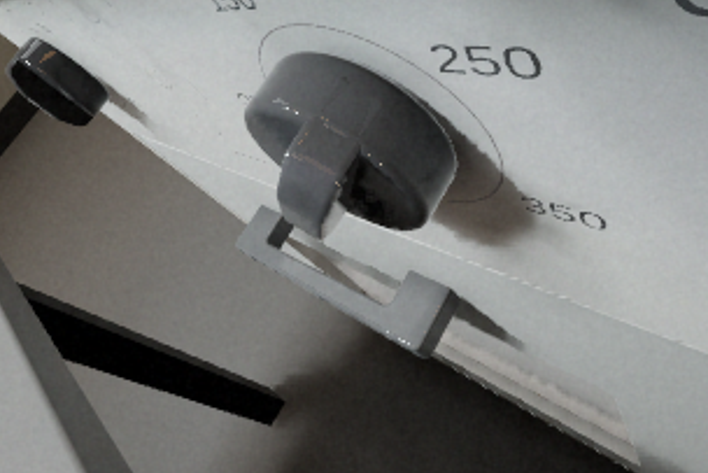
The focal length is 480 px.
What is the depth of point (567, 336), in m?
0.145
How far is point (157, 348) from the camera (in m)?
0.480
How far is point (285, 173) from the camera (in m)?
0.072
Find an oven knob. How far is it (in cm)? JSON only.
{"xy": [315, 113], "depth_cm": 7.1}
